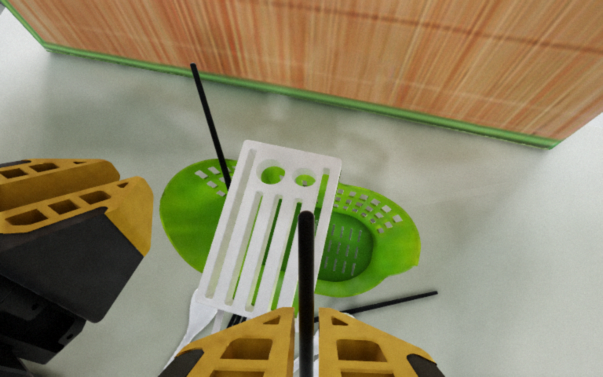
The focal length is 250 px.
For this image, is the camera closer to the surface at (407,196) or not, when compared with the white cutlery insert near (279,155)? (Y/N)
N

Does the camera see the surface at (270,143) from a shorter distance than the green cutlery caddy near (371,265)? (Y/N)
N

Which is the far one, the surface at (291,192) or the surface at (436,156)?
the surface at (436,156)

Is the surface at (107,138) nearer the camera than the black chopstick near (401,301) is? (Y/N)
N

